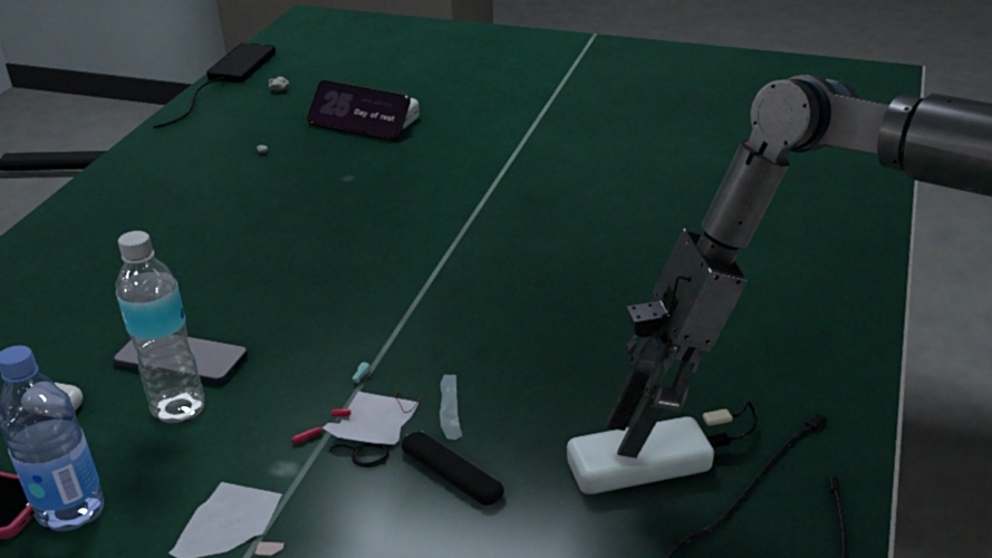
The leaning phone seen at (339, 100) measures 8 centimeters across.
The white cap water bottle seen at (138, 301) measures 6 centimeters across.
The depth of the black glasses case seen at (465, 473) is 121 centimeters.
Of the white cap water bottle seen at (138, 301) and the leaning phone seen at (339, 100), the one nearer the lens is the white cap water bottle.
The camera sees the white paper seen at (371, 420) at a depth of 130 centimeters.
